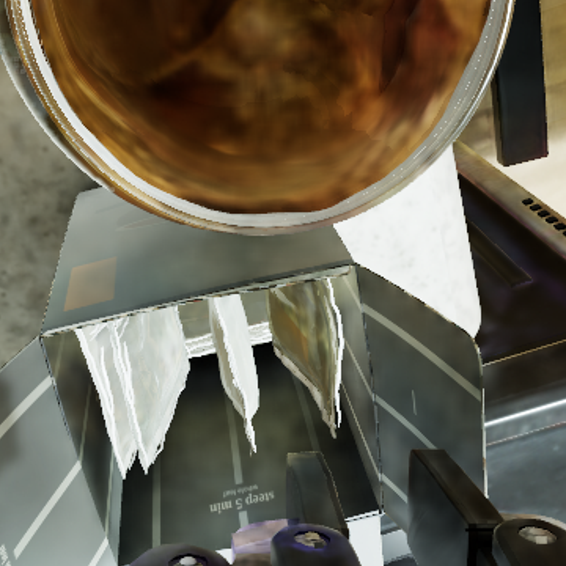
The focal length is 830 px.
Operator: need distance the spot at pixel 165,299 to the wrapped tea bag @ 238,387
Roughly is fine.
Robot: around 2 in
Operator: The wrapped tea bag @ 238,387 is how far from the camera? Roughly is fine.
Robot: around 10 in
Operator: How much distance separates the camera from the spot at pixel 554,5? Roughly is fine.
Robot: around 48 in
